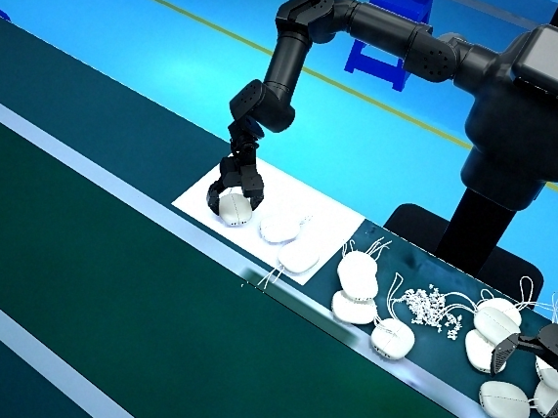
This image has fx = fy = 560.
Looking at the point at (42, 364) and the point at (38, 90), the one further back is the point at (38, 90).
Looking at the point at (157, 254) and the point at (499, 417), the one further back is the point at (157, 254).
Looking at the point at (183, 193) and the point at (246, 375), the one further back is the point at (183, 193).
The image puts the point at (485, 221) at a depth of 1.65 metres.
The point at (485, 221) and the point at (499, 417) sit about 0.64 metres from each other.
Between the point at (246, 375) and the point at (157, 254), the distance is 0.38 metres.
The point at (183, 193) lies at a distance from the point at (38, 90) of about 0.64 metres.
